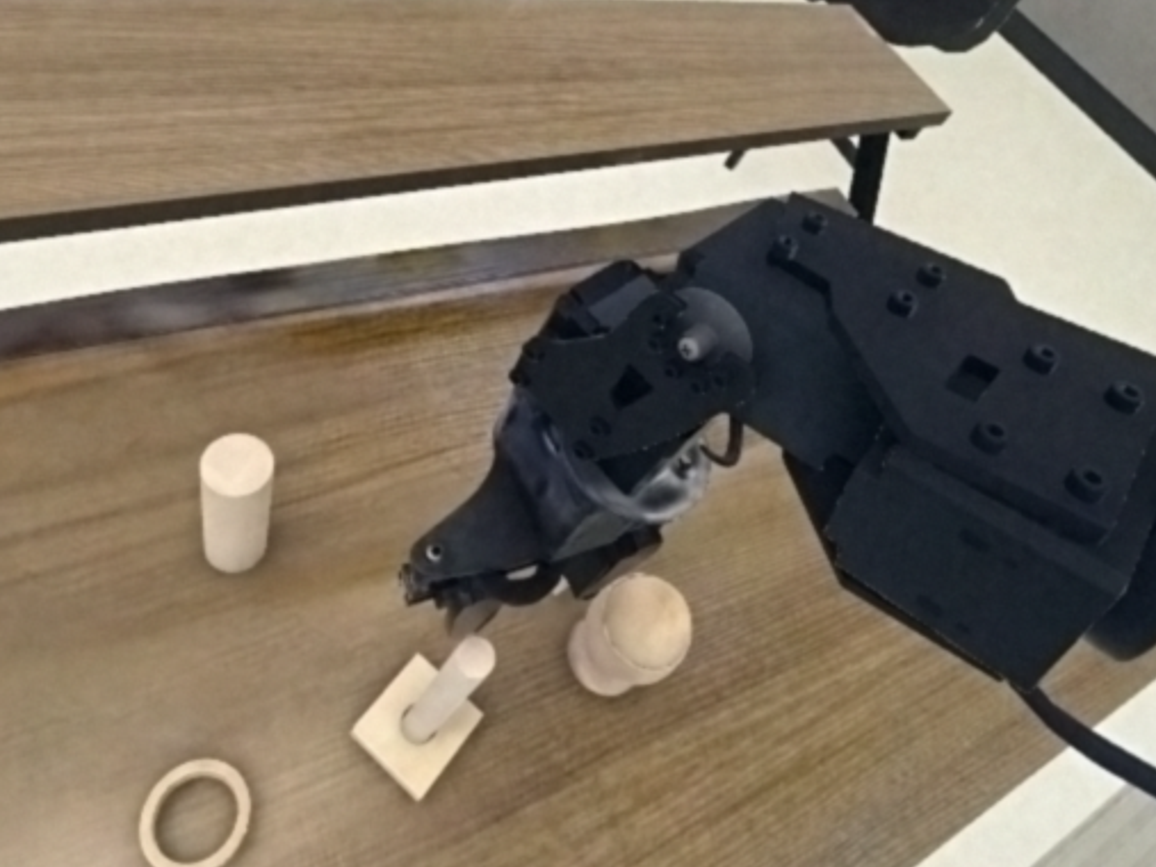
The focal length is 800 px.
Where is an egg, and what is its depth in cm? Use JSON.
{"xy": [653, 617], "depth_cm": 36.3}
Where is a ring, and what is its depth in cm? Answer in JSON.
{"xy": [210, 865], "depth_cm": 31.2}
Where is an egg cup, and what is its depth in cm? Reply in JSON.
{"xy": [609, 669], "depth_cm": 37.6}
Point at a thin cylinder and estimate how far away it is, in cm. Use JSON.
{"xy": [429, 708], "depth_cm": 32.6}
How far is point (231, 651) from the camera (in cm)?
37.3
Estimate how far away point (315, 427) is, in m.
0.453
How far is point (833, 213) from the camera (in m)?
0.157
